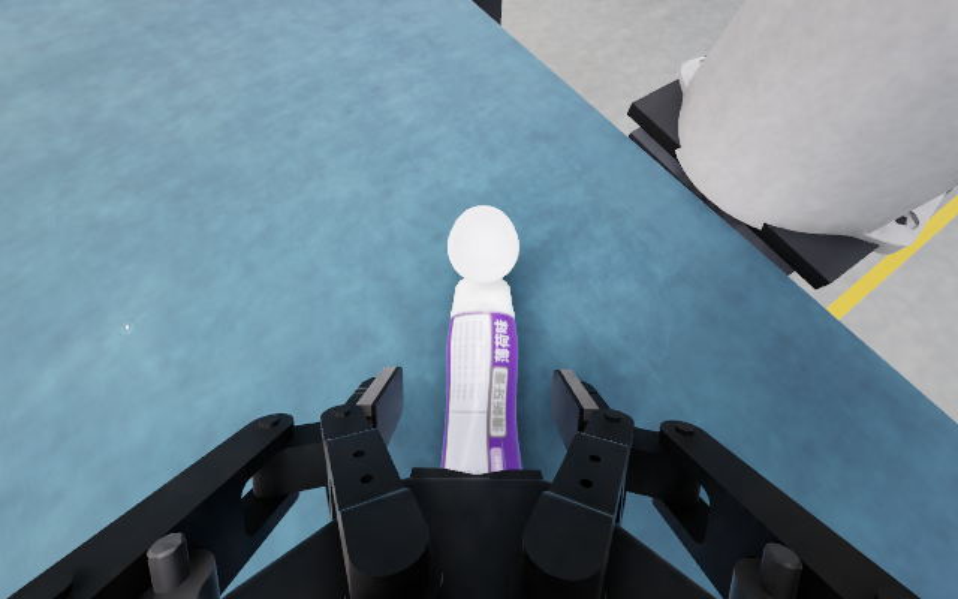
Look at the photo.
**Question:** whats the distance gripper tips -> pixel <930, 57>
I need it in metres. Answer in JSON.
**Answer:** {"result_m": 0.223}

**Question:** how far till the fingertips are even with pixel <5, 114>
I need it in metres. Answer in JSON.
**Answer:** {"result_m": 0.133}

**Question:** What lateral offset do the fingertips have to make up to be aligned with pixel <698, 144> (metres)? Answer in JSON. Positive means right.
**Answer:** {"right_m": 0.142}

